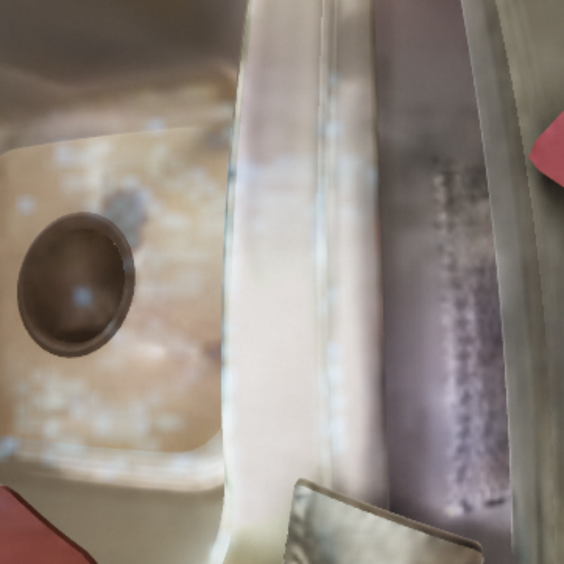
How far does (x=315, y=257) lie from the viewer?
5.61 inches

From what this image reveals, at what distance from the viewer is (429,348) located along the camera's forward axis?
13.7 centimetres

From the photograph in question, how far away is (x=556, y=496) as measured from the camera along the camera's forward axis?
9.0 centimetres

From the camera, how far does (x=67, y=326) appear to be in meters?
0.349

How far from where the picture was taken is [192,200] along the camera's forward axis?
331mm

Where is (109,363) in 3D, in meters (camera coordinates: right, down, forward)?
(-0.116, 0.053, 0.321)

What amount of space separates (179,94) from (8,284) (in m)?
0.186

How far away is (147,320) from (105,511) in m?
0.123

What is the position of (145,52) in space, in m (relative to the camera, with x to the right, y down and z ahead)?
(-0.093, -0.145, 0.297)

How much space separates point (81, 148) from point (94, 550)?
272mm

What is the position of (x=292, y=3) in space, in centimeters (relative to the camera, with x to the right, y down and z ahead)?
(0.0, -9.8, 16.1)

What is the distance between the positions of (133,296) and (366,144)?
229 millimetres

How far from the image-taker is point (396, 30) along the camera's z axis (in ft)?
0.517

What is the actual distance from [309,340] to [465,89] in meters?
0.096

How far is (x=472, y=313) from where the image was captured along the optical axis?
13.7 centimetres

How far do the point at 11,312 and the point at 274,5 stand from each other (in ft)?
0.954

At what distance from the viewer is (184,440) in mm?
302

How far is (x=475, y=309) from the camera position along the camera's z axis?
0.137 m
